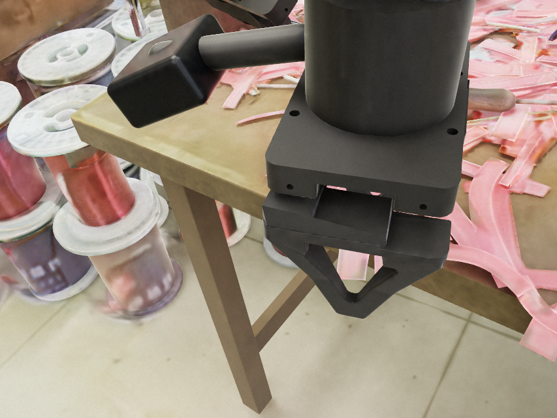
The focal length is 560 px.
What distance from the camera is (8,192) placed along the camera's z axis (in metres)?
1.091

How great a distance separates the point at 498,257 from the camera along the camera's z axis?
1.183 ft

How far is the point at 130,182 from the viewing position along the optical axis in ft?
3.791

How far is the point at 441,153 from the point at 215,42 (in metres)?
0.096

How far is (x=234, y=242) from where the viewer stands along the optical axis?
131.9 cm

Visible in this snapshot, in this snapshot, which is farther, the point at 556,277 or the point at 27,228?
the point at 27,228

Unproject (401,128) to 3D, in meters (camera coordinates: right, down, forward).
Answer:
(0.043, -0.028, 0.195)

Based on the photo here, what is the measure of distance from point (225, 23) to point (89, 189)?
536 millimetres

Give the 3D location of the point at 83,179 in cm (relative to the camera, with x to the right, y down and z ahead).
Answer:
(-35.4, -5.4, 100.0)

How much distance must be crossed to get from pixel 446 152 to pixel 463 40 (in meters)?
0.037

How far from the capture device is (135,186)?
114.4 centimetres

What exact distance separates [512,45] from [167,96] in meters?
0.448

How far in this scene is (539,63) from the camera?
1.712ft

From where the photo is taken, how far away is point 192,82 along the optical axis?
21.3 cm

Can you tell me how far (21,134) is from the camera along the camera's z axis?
3.067 ft

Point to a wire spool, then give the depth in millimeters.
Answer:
[142,269], 1133 millimeters

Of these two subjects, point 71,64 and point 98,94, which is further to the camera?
point 71,64
